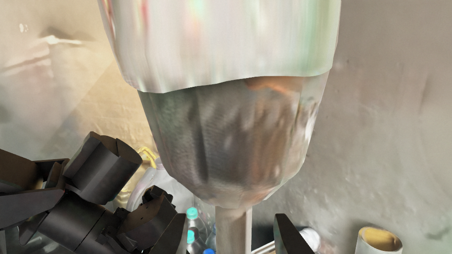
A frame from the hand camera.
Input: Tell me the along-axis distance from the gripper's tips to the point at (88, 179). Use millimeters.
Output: 145 millimeters
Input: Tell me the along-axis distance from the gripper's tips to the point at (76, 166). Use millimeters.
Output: 156 millimeters
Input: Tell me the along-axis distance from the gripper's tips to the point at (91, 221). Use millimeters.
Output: 130 millimeters
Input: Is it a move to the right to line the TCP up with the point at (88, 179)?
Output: no
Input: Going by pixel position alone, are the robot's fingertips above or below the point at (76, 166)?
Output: below
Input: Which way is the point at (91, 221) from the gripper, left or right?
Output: left
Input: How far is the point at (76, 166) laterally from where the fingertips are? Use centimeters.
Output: left by 16.5 centimeters
